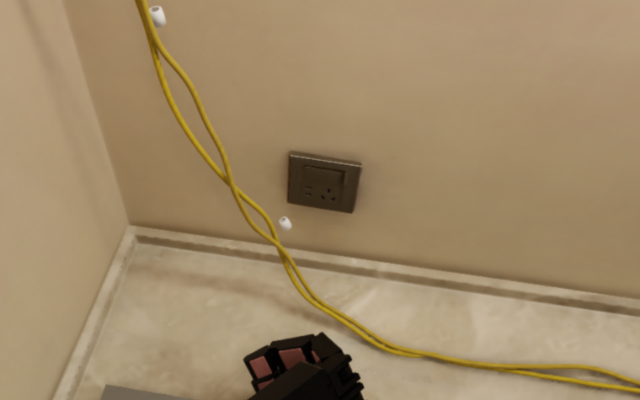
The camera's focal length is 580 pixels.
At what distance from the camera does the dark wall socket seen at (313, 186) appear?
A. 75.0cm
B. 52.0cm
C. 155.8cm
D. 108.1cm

A. 75.0cm

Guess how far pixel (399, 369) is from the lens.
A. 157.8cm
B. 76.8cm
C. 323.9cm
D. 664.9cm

B. 76.8cm

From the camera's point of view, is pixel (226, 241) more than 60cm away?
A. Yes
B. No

A. Yes

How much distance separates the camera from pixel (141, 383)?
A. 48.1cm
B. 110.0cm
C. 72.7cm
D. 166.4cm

C. 72.7cm

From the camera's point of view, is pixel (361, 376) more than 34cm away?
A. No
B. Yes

B. Yes

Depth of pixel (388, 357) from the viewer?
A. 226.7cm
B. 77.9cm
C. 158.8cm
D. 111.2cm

B. 77.9cm

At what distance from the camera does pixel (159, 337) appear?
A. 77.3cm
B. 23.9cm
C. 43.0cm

A. 77.3cm

